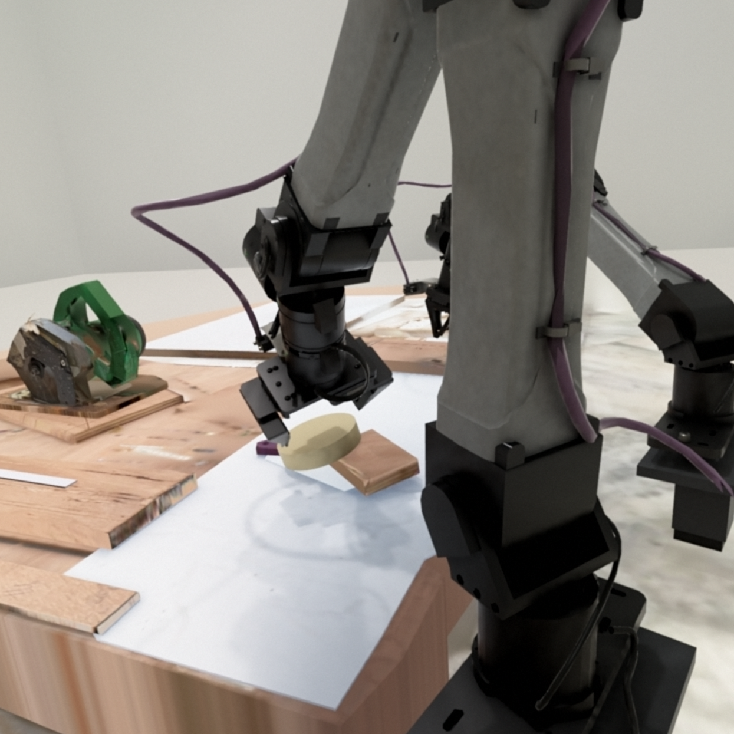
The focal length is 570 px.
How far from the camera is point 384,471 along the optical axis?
2.021ft

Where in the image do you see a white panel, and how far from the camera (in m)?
[208, 338], 1.408 m

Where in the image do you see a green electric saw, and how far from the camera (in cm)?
(76,378), 91.4 cm

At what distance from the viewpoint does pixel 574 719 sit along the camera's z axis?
0.288 metres

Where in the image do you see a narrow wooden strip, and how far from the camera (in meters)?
(97, 607), 0.457 meters

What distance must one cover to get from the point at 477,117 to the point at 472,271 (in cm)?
6.5

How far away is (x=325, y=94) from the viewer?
1.164 feet

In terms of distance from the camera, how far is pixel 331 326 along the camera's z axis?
46.4 cm

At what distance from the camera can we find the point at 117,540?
1.815ft

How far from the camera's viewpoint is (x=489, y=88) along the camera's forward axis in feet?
0.744

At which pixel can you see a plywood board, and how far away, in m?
(72,431), 0.835 m

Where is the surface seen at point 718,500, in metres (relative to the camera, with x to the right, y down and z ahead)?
(0.395, 0.150, 0.645)

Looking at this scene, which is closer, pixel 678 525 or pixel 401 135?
pixel 401 135

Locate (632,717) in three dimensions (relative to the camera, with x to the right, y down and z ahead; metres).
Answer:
(0.138, 0.182, 0.298)

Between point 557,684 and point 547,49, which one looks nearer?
point 547,49

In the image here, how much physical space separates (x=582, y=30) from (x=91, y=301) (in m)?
0.884

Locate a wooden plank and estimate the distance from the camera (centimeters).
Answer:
(128, 496), 61.5 centimeters

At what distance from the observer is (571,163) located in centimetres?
22.7

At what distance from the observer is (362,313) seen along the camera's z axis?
1.588 meters

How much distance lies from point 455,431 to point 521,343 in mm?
59

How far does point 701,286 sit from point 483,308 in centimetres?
50.8

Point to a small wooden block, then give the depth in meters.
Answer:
(384, 461), 0.636 meters

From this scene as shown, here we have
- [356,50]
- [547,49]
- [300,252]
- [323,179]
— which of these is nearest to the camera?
[547,49]
